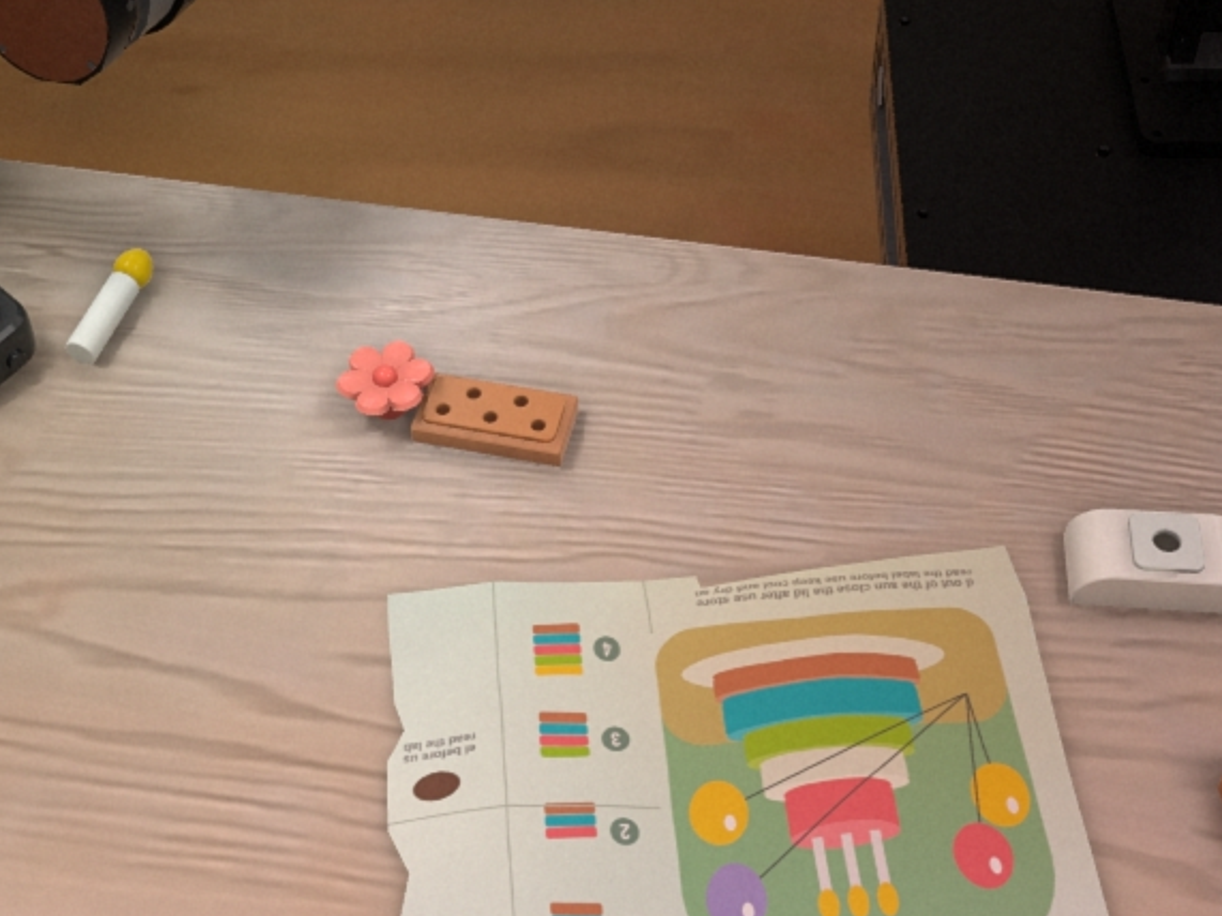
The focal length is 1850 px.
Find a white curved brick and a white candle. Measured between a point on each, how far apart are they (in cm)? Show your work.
White curved brick: pixel (1167, 557), depth ~ 67.4 cm
White candle: pixel (116, 285), depth ~ 82.8 cm
Difference in the image plane ~ 42.4 cm
Depth difference = 82.8 - 67.4 = 15.4 cm
Total distance = sqrt(difference in the image plane**2 + depth difference**2) = sqrt(42.4**2 + 15.4**2) = 45.1 cm
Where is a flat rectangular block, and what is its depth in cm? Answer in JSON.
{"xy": [510, 416], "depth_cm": 76.0}
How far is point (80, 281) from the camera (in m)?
0.855
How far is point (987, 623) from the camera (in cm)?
68.3
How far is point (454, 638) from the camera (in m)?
0.701
